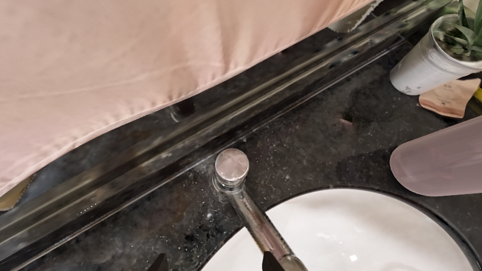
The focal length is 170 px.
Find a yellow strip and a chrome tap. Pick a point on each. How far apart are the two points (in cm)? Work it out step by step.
Yellow strip: pixel (478, 93), depth ≈ 25.9 cm
Chrome tap: pixel (237, 161), depth ≈ 15.5 cm
Gap in the image plane ≈ 38.7 cm
Depth gap = 25.9 - 15.5 = 10.4 cm
Straight-line distance = sqrt(gap in the image plane^2 + depth gap^2) = sqrt(38.7^2 + 10.4^2) = 40.1 cm
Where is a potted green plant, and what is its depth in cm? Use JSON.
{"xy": [446, 55], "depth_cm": 20.3}
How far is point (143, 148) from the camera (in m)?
0.165
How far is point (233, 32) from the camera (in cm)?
9.2
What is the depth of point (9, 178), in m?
0.091
